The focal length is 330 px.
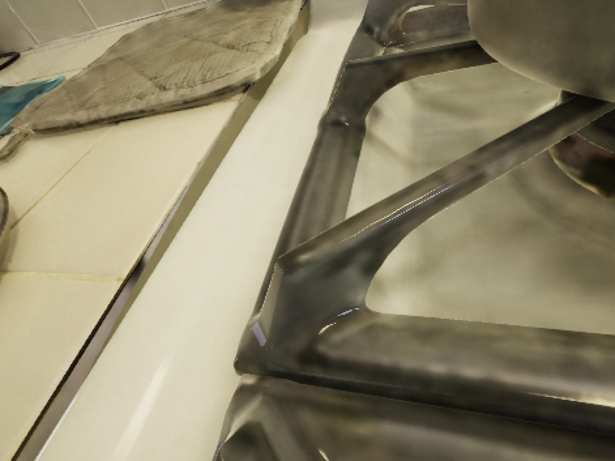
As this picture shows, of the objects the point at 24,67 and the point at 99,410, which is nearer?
the point at 99,410

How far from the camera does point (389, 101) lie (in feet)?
0.576

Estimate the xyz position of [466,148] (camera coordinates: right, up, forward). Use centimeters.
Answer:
(7.9, 4.1, 16.2)

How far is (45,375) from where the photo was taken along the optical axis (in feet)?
0.284

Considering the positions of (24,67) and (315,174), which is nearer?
(315,174)

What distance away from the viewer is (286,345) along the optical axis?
77 millimetres

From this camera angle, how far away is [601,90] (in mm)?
73

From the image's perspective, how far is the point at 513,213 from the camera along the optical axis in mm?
129

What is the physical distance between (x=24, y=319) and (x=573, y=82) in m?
0.166

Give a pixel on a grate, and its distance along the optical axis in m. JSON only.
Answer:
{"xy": [291, 328], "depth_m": 0.076}

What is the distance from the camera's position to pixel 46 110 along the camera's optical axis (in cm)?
21.5

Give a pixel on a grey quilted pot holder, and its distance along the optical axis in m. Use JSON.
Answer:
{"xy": [200, 56], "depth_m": 0.197}

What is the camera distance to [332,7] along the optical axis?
0.850ft

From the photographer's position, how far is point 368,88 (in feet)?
0.424

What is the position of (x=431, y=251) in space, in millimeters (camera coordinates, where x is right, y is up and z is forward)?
(48, -8, 126)

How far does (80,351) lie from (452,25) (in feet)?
0.773

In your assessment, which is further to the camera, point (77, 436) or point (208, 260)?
point (208, 260)

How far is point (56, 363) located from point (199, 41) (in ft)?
0.716

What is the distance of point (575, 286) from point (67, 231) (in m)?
0.183
